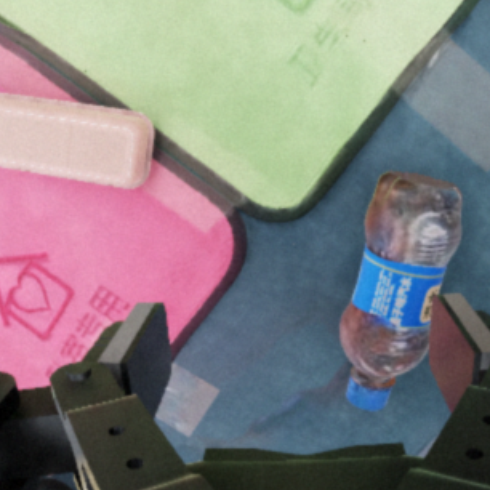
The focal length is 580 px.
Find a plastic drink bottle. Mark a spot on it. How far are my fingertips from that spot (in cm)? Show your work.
Where the fingertips would meet: at (299, 332), depth ≈ 15.1 cm
Plastic drink bottle: at (425, 229), depth ≈ 32.2 cm
Ahead = object depth - fingertip depth = 32.2 - 15.1 = 17.1 cm
Right of the fingertips ≈ 7.8 cm
Down from the fingertips ≈ -2.5 cm
Total distance = √(ahead² + right² + down²) = √(17.1² + 7.8² + (-2.5)²) = 19.0 cm
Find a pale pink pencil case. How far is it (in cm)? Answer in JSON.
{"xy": [79, 138], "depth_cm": 34.4}
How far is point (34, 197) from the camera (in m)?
0.384
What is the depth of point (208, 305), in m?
0.399
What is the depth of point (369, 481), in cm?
7.5
